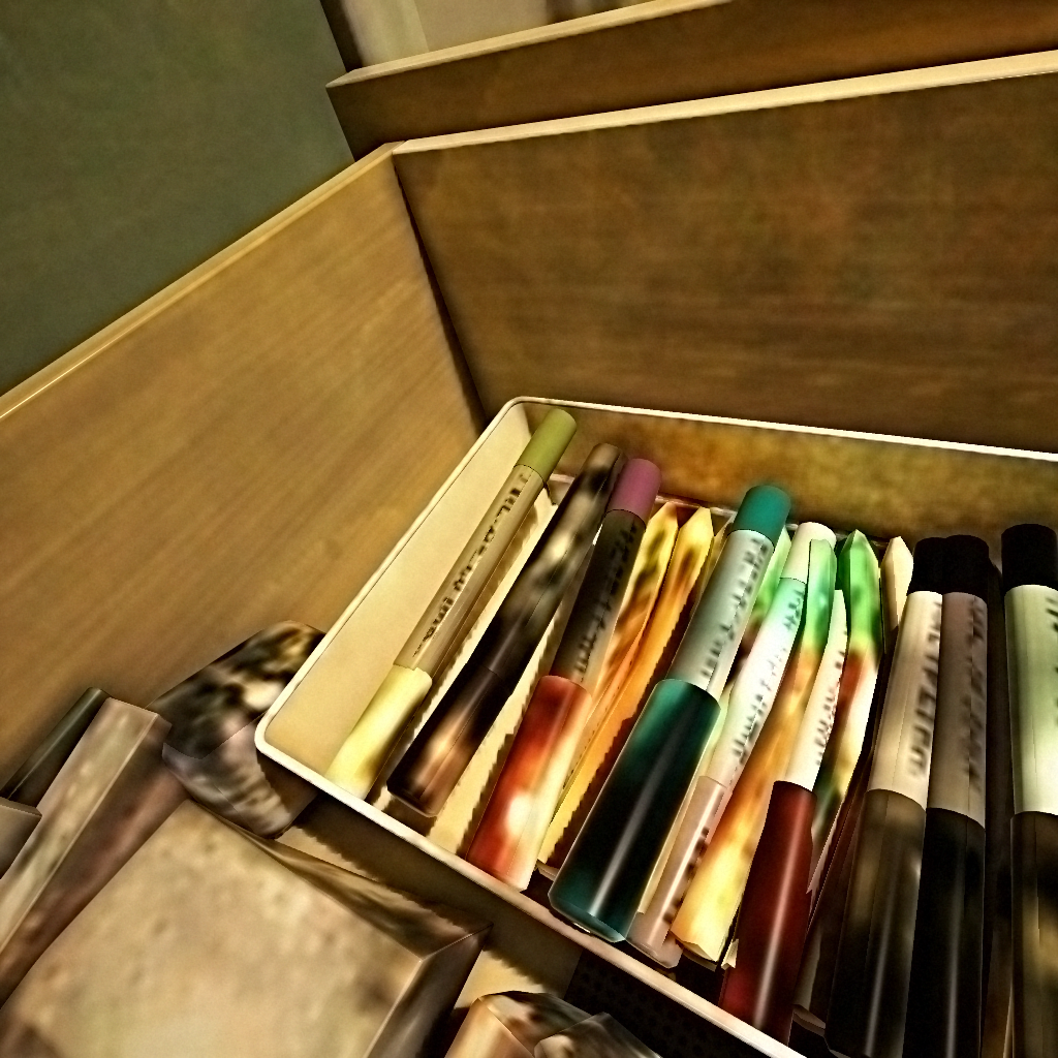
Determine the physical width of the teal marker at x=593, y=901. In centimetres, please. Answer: 1.6
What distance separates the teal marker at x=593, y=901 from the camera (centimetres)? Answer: 11.2
